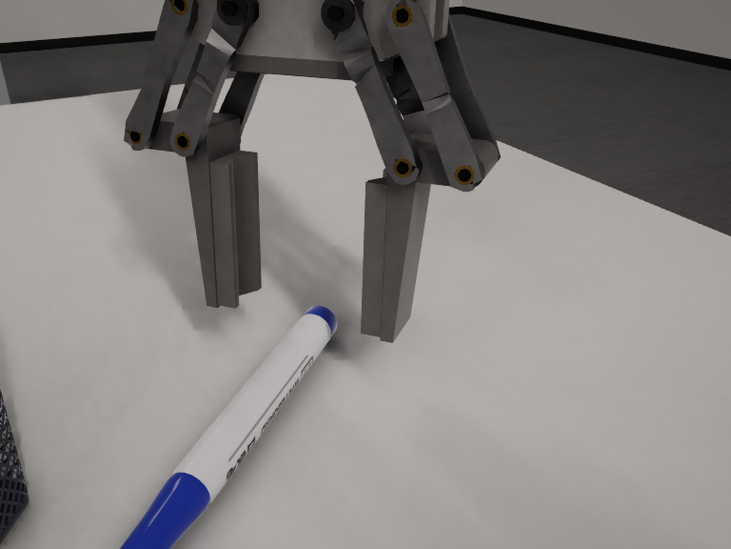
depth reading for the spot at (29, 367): 27 cm.
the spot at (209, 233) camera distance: 25 cm.
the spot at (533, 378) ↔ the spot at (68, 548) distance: 17 cm.
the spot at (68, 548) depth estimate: 20 cm.
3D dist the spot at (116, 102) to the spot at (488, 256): 42 cm.
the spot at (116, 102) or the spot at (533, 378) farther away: The spot at (116, 102).
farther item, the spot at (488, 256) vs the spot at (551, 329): The spot at (488, 256).
